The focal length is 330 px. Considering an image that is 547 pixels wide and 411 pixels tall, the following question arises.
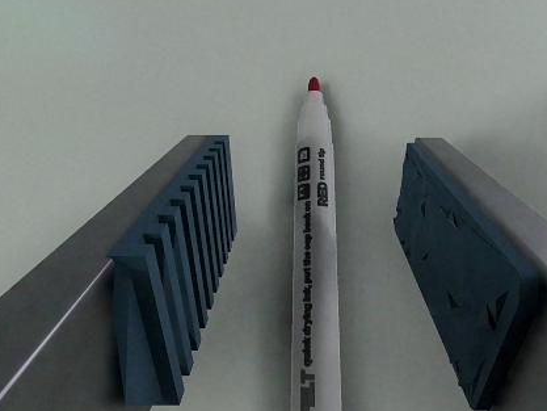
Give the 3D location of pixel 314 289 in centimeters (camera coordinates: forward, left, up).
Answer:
(9.0, -1.2, -2.1)

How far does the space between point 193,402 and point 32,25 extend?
0.15 meters

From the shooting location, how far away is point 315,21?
12.7 cm

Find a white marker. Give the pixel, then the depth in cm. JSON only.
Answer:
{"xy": [319, 244], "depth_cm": 9.3}

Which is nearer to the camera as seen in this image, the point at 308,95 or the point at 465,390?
the point at 465,390

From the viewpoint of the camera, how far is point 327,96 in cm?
11.8

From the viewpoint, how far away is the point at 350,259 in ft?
0.34

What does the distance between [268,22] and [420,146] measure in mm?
95

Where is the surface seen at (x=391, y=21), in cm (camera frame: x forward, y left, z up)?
(12.4, -4.8, 7.5)

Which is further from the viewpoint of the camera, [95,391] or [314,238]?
[314,238]

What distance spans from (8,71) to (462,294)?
0.540 feet

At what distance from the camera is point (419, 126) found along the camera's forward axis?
112 millimetres

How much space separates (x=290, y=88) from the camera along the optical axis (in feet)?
0.39

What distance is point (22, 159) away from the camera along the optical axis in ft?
0.40

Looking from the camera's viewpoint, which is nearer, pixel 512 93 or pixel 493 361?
pixel 493 361

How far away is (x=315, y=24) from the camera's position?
4.98 inches

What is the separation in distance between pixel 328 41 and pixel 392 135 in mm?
47

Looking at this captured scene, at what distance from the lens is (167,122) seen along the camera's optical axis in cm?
12.1
